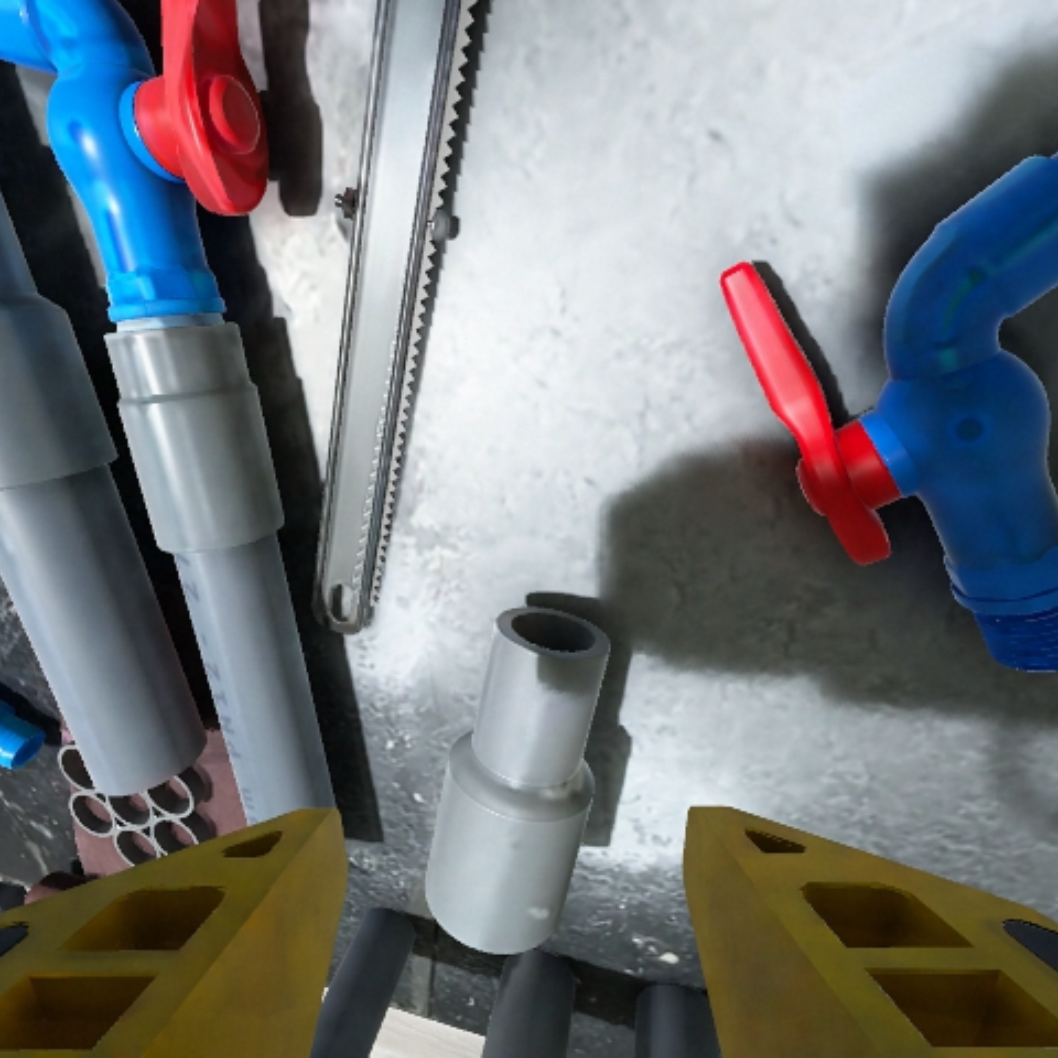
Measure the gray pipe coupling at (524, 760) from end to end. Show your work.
True size ≈ 9.1 cm
Edges: (477, 949), (562, 611)
Size in the image = √((562 − 477)² + (949 − 611)²) = 349 px
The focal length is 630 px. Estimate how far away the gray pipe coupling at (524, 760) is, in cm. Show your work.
Distance = focal length × true size / size in the image = 630 × 9.1 / 349 = 16.4 cm
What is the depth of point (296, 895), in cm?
7.3
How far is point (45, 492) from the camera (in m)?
0.17
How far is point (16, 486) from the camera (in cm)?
16.2
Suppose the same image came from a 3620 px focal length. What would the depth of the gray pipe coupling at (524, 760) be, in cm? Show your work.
Distance = focal length × true size / size in the image = 3620 × 9.1 / 349 = 94.4 cm
